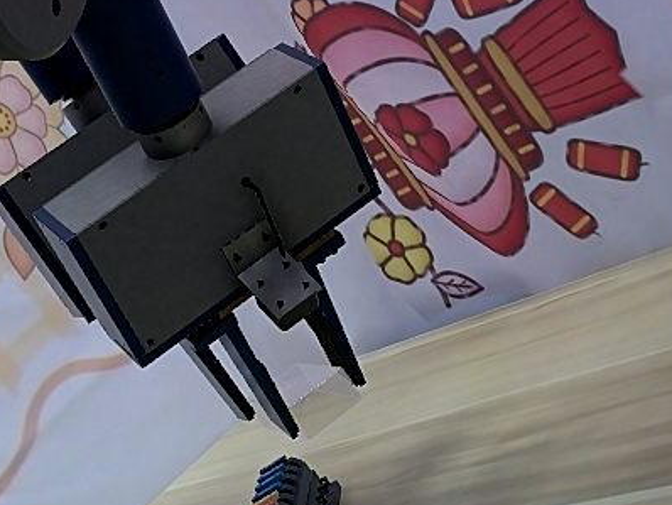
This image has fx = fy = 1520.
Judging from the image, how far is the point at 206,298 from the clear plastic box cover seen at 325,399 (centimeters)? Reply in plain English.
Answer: The direct distance between the point at 206,298 and the clear plastic box cover seen at 325,399 works out to 11.1 cm.
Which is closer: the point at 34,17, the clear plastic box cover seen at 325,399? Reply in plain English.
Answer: Between the point at 34,17 and the clear plastic box cover seen at 325,399, the one closer to the camera is the point at 34,17.
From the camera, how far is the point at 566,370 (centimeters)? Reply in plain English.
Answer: Relative to the camera, the point at 566,370 sits at a depth of 88.1 cm.
